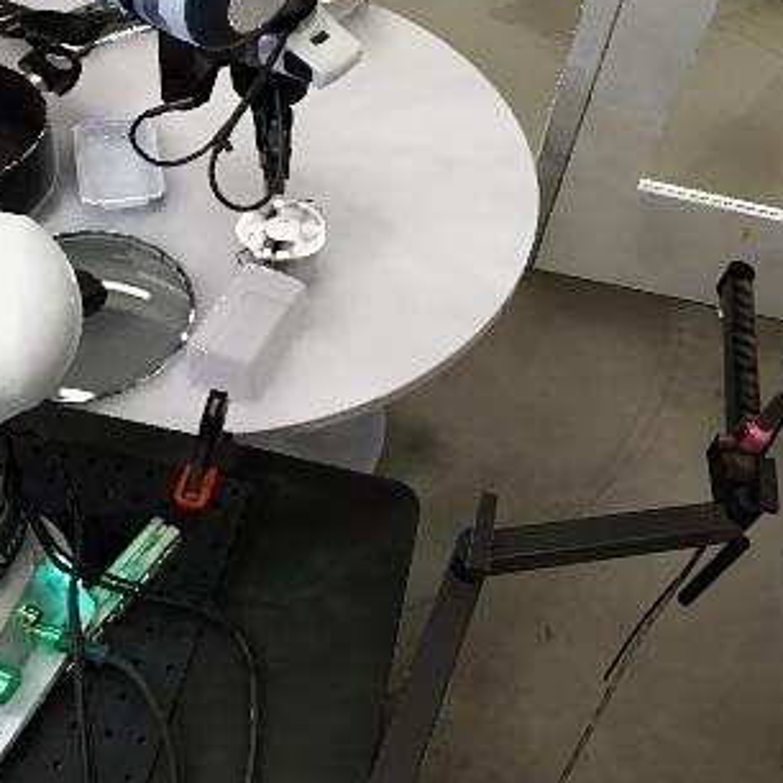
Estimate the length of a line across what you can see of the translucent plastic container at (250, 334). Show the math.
Physical size ~ 9.5 cm
Endpoints: (211, 309), (284, 355)
Size in the image = sqrt((284 - 211)**2 + (355 - 309)**2) = 86 px
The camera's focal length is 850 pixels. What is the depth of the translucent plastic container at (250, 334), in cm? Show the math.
Distance from the camera = focal length * physical size / size in the image = 850 * 9.5 / 86 = 93.9 cm
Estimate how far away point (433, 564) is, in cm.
160.6
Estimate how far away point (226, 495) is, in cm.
75.5
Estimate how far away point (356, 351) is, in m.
1.009
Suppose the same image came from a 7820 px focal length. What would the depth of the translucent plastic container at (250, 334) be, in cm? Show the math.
Distance from the camera = focal length * physical size / size in the image = 7820 * 9.5 / 86 = 863.8 cm
